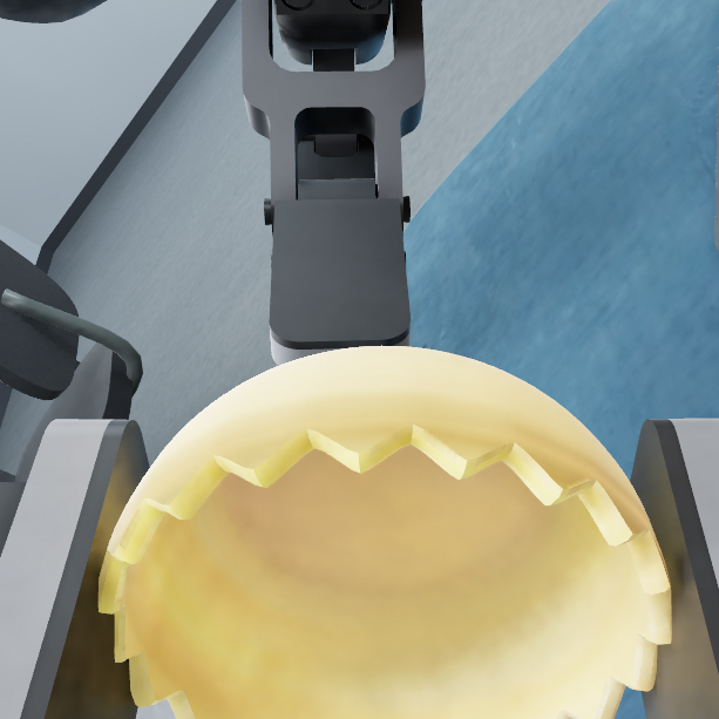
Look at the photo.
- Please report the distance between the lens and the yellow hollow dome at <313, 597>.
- Approximately 0.109 m.
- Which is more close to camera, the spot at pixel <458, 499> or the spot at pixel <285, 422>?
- The spot at pixel <285, 422>.
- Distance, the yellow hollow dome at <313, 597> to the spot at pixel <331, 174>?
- Approximately 0.140 m.
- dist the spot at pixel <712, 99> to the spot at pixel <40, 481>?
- Approximately 0.531 m.
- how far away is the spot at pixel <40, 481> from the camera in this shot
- Approximately 0.088 m.
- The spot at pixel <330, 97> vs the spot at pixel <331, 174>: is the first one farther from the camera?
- Nope.
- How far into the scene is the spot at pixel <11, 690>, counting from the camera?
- Approximately 0.074 m.
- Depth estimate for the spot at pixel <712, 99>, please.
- Approximately 0.555 m.
